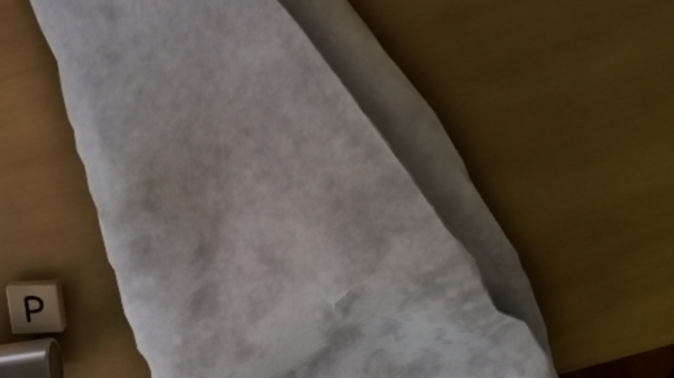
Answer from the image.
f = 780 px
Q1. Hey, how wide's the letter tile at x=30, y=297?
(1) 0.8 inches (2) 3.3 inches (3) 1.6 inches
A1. (1) 0.8 inches

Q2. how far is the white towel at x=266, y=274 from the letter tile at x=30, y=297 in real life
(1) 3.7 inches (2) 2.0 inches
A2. (1) 3.7 inches

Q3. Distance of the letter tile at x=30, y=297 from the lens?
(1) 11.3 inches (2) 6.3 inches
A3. (1) 11.3 inches

